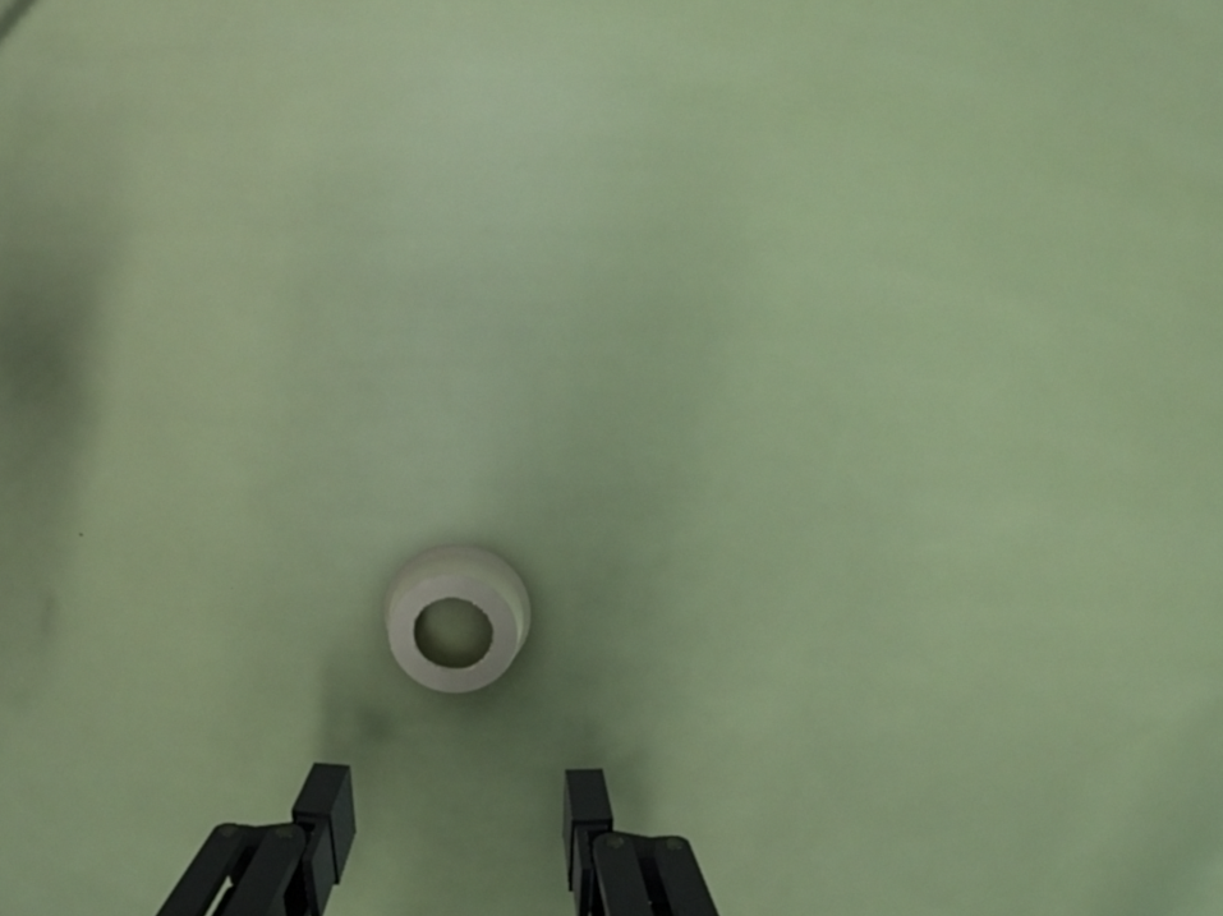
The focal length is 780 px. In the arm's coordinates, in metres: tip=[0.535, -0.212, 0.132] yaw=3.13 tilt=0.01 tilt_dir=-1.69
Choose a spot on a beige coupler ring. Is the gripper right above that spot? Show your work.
Beige coupler ring: pixel (461, 575)
Going straight down, the gripper lands at: (467, 725)
Gap right in the image ≈ 0.000 m
Gap up in the image ≈ 0.045 m
Image right, in the arm's axes = (cos(yaw), sin(yaw)) = (cos(3.13), sin(3.13)) = (-1.000, 0.012)
Image up, in the arm's axes = (-sin(yaw), cos(yaw)) = (-0.012, -1.000)
Move = gap right · image right + gap up · image up = 0.000 · (-1.000, 0.012) + 0.045 · (-0.012, -1.000) = (-0.001, -0.045) m
Target = tip + move = (0.535, -0.212) + (-0.001, -0.045) = (0.534, -0.257) m
Distance to move = √((-0.001)² + (-0.045)²) = 0.045 m
Lined up (within 0.02 m)? 0.045 ≥ 0.02, so no
